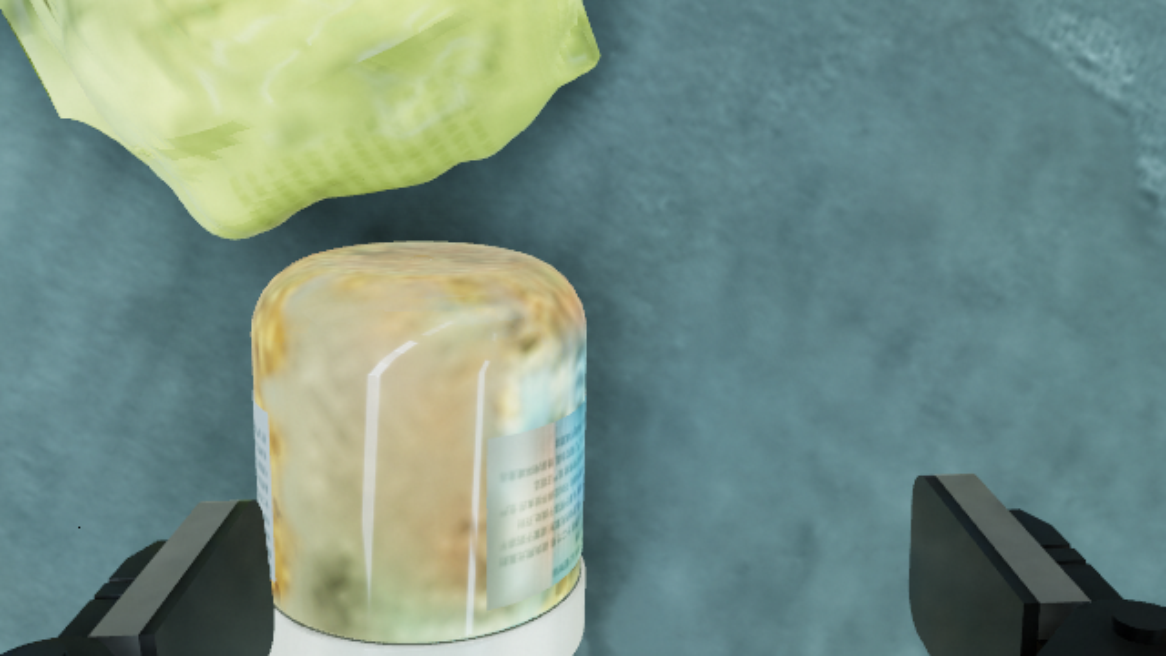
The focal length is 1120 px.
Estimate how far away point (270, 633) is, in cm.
14.8
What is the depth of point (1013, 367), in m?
0.260
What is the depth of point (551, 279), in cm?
21.4
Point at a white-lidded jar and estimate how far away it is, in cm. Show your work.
Pixel: (463, 461)
Edges: (419, 242), (419, 643)
Apparent size = 643 − 242 = 401 px
Real size ≈ 7.7 cm
Depth = focal length × real size ÷ apparent size = 1120 × 7.7 ÷ 401 = 21.5 cm
